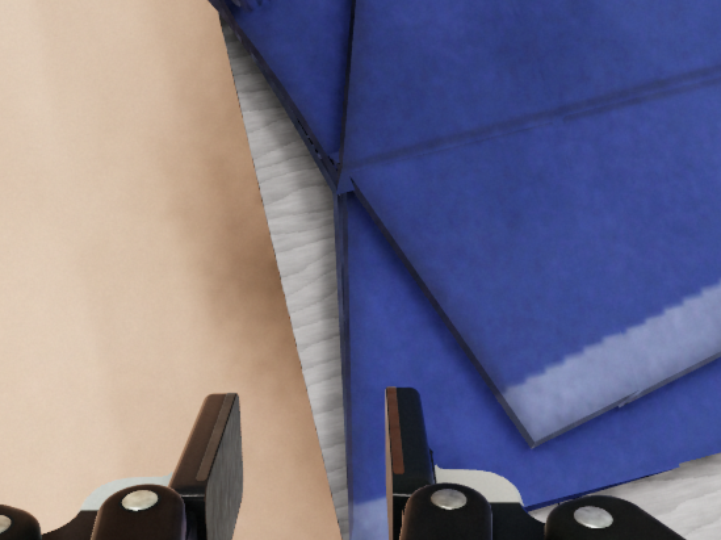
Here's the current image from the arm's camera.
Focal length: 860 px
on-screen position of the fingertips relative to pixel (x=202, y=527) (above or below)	above
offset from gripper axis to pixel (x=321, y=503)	left: 0.003 m, down: 0.073 m
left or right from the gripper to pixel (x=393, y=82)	right
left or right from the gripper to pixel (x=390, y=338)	right
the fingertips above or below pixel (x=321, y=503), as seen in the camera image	above
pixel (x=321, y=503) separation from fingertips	0.121 m
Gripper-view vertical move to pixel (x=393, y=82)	up
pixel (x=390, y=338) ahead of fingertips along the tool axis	0.041 m
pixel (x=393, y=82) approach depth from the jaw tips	0.067 m
